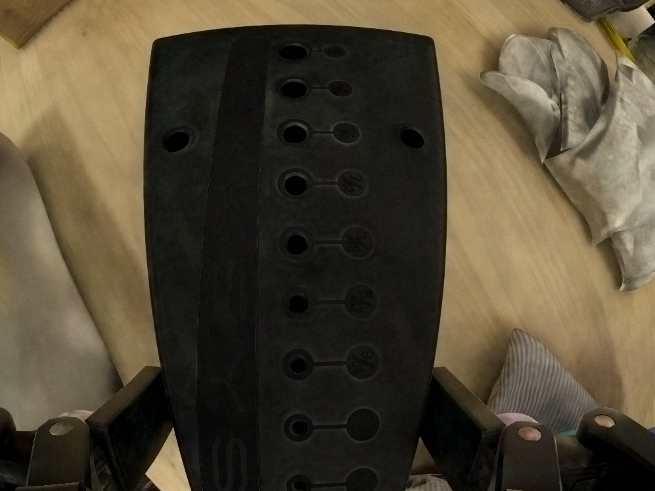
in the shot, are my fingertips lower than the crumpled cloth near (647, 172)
Yes.
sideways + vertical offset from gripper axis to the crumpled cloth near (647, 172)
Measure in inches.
Move the gripper 7.9 in right and 3.7 in up.
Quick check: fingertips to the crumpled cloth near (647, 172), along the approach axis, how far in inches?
Approx. 0.3 in.
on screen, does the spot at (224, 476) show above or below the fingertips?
In the photo, the spot at (224, 476) is below the fingertips.
